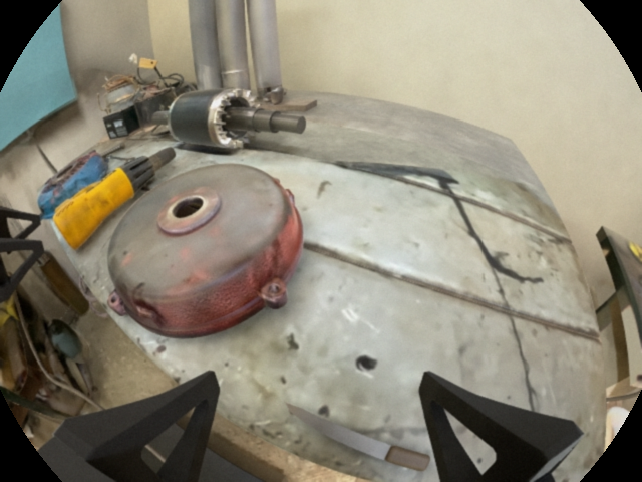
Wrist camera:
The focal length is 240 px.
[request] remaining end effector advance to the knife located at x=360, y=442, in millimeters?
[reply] 13 millimeters
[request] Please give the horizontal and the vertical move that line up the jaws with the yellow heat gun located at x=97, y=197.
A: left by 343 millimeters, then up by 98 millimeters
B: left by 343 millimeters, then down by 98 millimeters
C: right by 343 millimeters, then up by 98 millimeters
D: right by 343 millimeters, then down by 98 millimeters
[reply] A
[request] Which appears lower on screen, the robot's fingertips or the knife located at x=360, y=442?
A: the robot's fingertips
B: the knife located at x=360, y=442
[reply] B
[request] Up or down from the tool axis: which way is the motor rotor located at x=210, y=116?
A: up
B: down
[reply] A
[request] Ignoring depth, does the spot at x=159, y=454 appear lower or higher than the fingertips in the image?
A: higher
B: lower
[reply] B
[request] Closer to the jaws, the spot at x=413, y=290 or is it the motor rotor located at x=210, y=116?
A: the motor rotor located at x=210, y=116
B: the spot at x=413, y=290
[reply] B
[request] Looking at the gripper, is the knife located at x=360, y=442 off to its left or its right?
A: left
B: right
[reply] B
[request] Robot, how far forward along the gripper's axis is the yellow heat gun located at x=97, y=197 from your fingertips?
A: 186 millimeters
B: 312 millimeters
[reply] A
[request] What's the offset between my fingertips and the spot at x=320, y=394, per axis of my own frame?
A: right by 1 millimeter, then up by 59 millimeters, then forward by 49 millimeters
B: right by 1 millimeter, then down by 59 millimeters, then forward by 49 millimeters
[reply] B
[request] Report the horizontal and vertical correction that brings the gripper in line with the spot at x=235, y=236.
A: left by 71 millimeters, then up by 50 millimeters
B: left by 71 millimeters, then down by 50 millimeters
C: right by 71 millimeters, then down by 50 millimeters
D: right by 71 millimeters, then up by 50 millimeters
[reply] A
